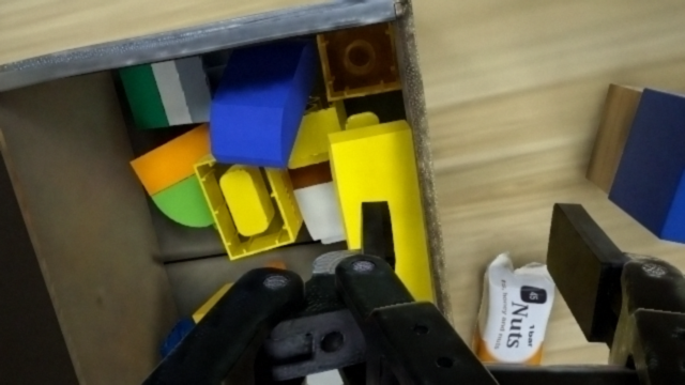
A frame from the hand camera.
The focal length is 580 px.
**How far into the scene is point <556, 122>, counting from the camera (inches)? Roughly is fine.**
12 inches

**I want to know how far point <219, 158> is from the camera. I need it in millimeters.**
242 millimeters

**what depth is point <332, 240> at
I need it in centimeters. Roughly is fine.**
31 centimeters

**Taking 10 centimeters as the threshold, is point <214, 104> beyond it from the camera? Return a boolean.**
true

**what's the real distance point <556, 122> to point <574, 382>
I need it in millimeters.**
233 millimeters

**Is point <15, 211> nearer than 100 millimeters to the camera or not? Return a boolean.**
false

